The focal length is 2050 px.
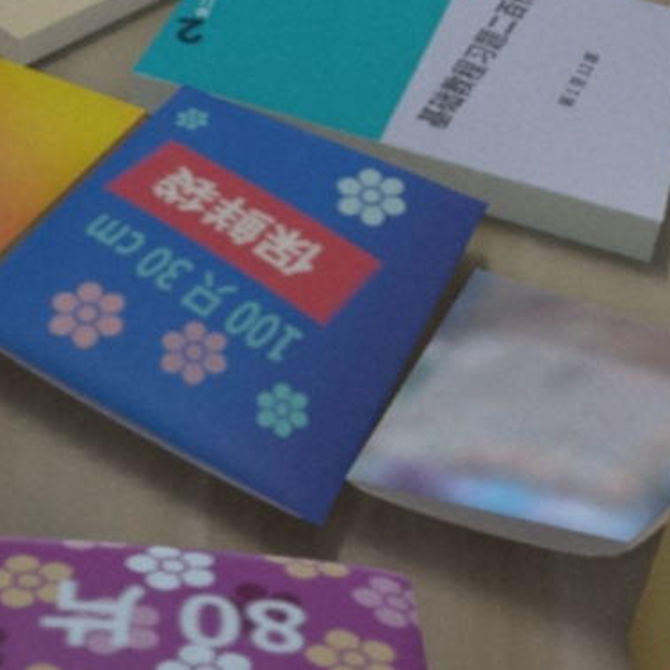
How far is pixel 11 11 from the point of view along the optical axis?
1018 mm

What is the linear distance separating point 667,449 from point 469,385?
0.285 ft

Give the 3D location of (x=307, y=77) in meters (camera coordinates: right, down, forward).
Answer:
(-0.013, -0.126, 1.001)

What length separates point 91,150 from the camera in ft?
3.066

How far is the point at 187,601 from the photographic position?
2.305ft

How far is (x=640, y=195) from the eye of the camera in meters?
0.961

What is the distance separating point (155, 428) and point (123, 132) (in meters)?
0.190

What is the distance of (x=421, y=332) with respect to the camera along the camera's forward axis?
2.868ft

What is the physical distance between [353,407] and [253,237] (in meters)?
0.104

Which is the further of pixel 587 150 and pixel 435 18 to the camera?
pixel 435 18

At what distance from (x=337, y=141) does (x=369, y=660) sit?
0.347 m

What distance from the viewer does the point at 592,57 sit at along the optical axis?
1047mm

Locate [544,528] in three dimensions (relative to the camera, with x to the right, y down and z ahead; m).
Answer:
(0.080, 0.074, 0.784)

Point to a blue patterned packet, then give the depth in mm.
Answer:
(278,369), 836 mm

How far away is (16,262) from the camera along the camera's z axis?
866 millimetres

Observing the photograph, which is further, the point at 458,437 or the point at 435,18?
the point at 435,18

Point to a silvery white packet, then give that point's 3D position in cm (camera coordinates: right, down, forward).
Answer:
(544, 405), at (8.6, 2.9, 83.7)

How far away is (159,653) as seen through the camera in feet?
2.244
